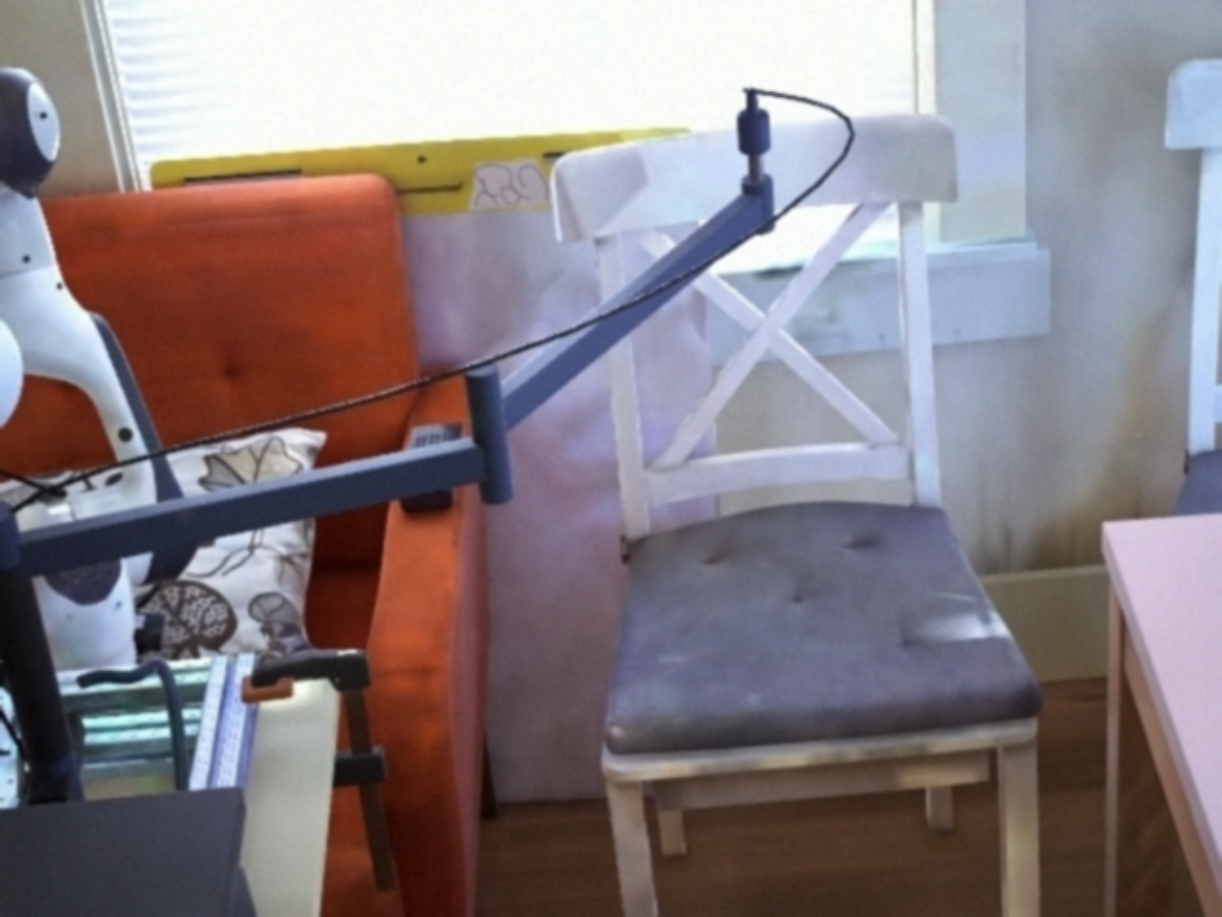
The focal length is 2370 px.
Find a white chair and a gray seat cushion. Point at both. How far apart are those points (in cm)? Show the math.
White chair: pixel (907, 163), depth ≈ 255.0 cm
Gray seat cushion: pixel (795, 593), depth ≈ 254.6 cm
Offset across the image ≈ 47.8 cm
Depth offset = 255.0 - 254.6 = 0.4 cm
Straight-line distance = √(offset across the image² + depth offset²) = √(47.8² + 0.4²) = 47.8 cm
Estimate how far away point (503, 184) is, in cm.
270.8
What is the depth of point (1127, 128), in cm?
277.9
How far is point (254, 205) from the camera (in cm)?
266.3
